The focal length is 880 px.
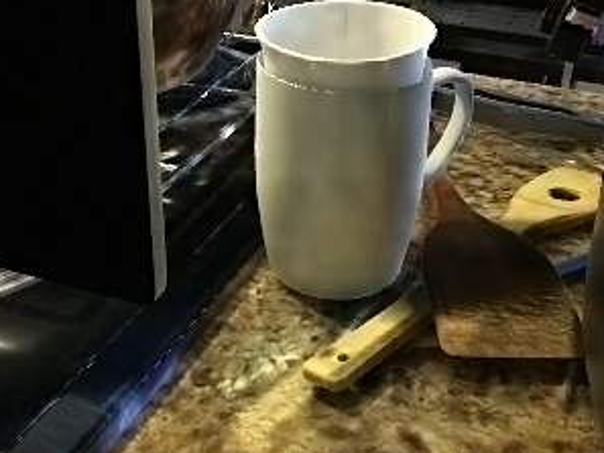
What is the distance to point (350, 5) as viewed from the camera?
46.9 cm

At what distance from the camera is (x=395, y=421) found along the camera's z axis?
0.399 m

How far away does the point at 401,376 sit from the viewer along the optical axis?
1.396 ft

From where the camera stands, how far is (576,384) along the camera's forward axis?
42.3 centimetres

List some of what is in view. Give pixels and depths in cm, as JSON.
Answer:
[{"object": "wooden spatula", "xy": [533, 313], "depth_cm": 44.1}, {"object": "white mug", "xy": [369, 159], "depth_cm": 42.3}, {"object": "white cup", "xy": [367, 35], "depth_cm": 47.6}, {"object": "wooden utensil", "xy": [336, 368], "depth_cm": 40.6}]

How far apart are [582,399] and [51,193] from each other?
0.971 ft

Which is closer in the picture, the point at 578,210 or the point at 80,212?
the point at 80,212

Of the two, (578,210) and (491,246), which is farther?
(578,210)

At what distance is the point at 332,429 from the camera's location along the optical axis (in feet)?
1.292

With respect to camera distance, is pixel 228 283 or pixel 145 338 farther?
pixel 228 283

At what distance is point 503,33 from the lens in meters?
0.994

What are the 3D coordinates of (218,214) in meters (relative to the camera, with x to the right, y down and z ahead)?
(-0.049, -0.008, 0.524)

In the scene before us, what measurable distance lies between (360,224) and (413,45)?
100 mm

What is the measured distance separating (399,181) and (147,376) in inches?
6.01

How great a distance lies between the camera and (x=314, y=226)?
1.455ft

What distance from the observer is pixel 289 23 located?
1.520 feet

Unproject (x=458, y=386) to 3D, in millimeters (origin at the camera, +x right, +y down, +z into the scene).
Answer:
(74, 76, 420)

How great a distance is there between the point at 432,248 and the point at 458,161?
15.8 cm
